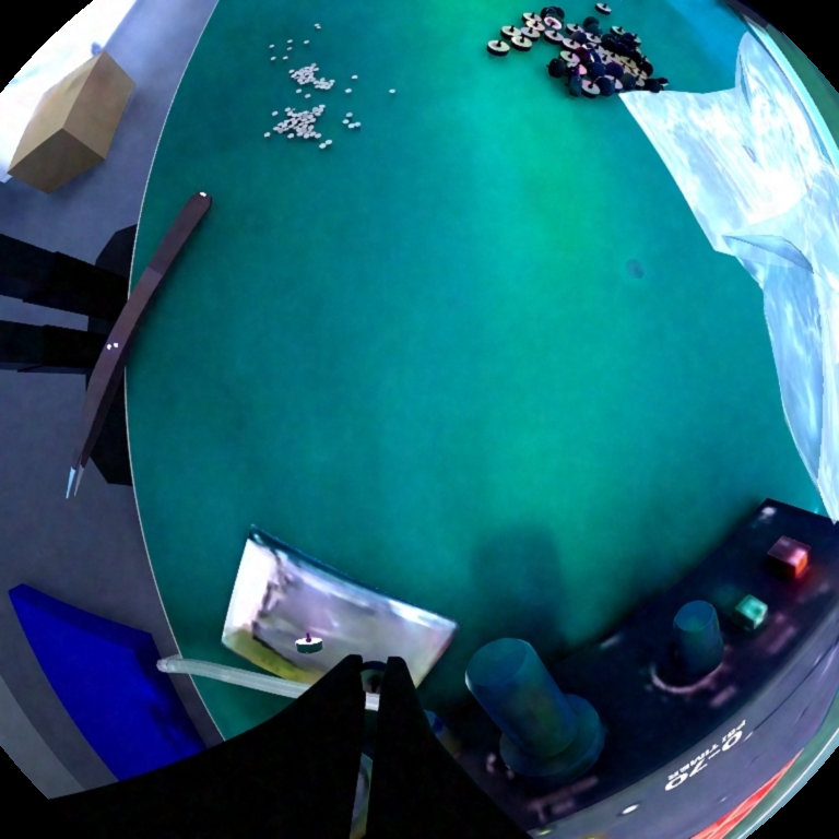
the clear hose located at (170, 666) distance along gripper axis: 0.9 inches
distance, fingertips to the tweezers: 4.7 inches
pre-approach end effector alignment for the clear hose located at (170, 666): 3.3 inches to the left and 1.5 inches down
